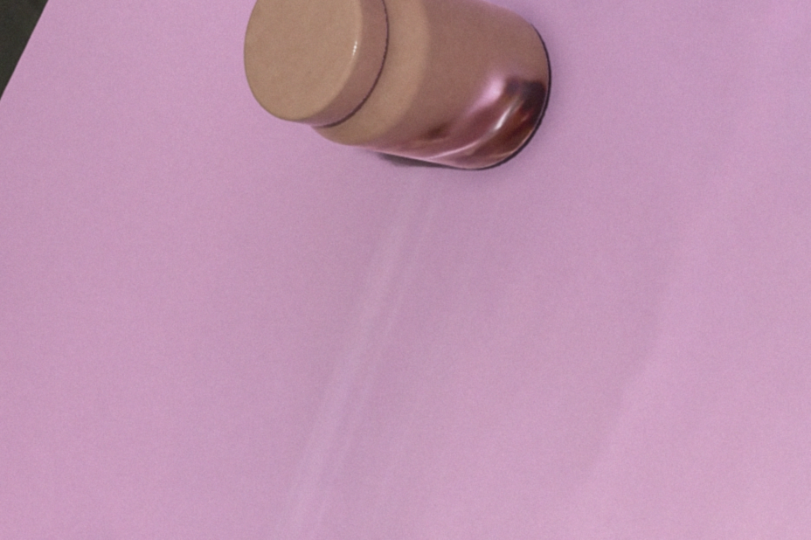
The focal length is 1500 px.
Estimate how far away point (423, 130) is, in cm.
48.9
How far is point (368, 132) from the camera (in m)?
0.481
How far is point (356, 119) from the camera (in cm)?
47.7
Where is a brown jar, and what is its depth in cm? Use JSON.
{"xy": [350, 62], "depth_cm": 45.6}
